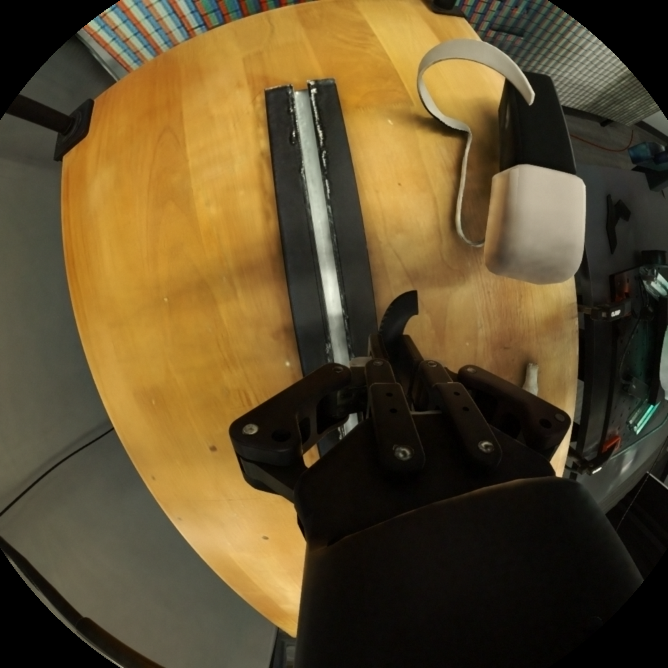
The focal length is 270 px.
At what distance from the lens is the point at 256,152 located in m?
0.21

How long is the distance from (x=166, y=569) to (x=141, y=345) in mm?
534

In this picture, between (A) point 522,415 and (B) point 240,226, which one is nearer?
(A) point 522,415

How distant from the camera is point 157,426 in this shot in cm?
26.2

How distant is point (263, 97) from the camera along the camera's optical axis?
0.636 ft

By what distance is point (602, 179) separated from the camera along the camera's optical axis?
0.19 m

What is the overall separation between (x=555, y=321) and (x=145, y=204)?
0.46m

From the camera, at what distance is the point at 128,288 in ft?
0.76

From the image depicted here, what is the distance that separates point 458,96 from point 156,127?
12.96 inches

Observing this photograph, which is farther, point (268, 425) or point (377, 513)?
point (268, 425)

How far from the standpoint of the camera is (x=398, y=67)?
18.3cm

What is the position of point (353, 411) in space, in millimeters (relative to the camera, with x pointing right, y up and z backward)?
(9, -35, -118)

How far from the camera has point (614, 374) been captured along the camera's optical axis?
0.746 feet

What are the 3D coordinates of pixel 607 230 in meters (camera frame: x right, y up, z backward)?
(0.341, 0.129, -0.200)

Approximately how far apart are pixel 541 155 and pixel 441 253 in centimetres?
12.4

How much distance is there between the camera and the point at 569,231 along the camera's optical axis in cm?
10.8
